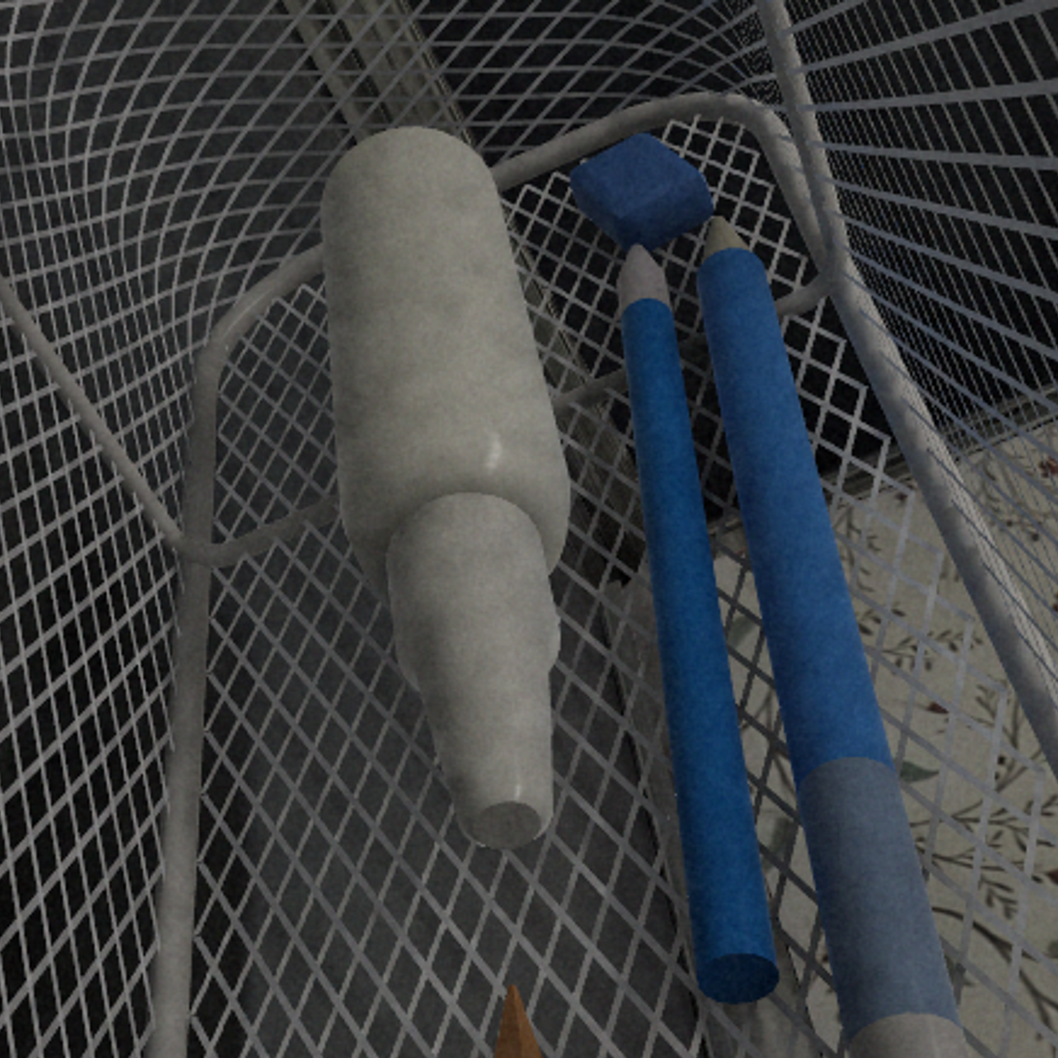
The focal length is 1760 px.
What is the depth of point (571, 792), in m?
0.174
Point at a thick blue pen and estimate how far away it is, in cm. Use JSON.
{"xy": [821, 644], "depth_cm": 16.2}
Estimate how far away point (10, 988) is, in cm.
22.8
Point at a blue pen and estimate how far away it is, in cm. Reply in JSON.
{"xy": [738, 882], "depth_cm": 14.9}
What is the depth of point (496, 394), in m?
0.189
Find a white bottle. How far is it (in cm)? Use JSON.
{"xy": [416, 370], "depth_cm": 19.3}
